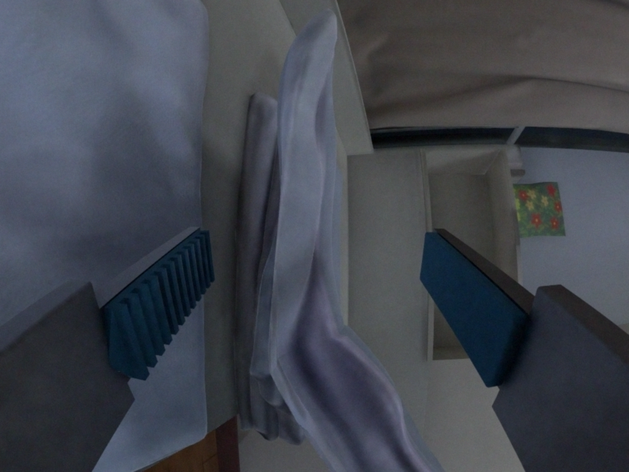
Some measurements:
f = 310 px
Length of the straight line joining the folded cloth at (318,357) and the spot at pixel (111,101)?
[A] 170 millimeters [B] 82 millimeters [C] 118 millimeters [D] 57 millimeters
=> [A] 170 millimeters
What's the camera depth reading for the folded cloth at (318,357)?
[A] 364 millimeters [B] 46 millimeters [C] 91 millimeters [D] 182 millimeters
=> [C] 91 millimeters
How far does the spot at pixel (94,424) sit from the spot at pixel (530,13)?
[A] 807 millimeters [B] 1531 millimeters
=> [A] 807 millimeters
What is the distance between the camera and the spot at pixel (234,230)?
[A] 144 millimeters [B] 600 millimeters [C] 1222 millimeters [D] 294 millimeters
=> [D] 294 millimeters
